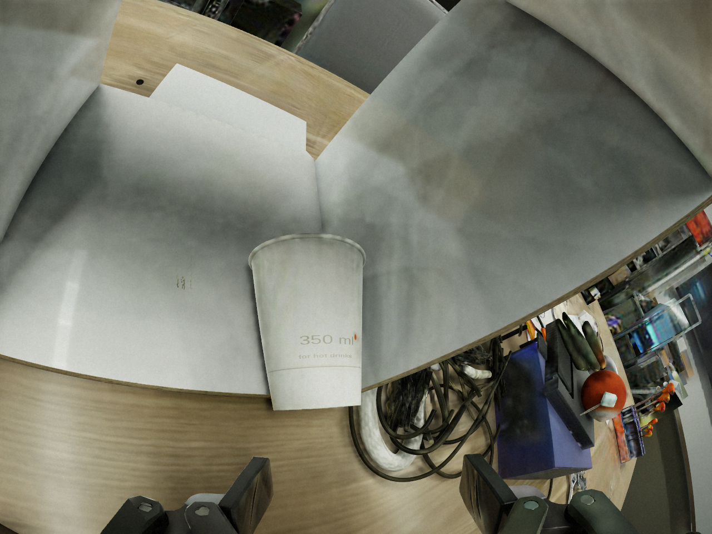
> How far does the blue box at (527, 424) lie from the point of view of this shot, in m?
About 0.351 m.
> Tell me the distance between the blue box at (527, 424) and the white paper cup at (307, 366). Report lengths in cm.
About 33.2 cm.
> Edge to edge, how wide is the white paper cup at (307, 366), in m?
About 0.068 m.
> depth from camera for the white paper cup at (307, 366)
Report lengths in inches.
About 7.3 in.
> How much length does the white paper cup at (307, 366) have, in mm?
About 109 mm.
